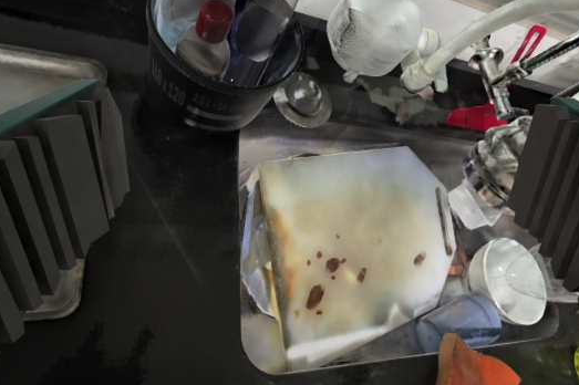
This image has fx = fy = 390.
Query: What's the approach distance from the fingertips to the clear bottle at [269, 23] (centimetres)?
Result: 37.7 centimetres
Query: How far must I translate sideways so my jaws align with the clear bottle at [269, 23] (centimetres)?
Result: 6.0 centimetres to the left
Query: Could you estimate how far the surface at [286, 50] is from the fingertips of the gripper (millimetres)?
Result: 426 millimetres
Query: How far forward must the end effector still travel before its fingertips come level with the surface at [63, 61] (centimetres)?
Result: 34.3 centimetres
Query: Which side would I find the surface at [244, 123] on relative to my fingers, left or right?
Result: left
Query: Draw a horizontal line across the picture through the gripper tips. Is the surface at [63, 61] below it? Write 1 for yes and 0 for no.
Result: 0
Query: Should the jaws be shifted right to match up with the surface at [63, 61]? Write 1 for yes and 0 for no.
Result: 0
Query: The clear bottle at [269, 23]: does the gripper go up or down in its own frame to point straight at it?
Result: down
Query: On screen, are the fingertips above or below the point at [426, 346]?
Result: above
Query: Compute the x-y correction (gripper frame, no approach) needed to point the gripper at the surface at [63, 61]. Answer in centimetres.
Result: 27.9 centimetres to the left; 6.4 centimetres down
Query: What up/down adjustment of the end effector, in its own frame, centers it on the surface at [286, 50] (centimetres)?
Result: 6.6 centimetres down
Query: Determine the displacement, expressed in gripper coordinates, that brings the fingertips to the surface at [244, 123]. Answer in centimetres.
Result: 9.9 centimetres to the left; 15.0 centimetres down; 38.4 centimetres forward
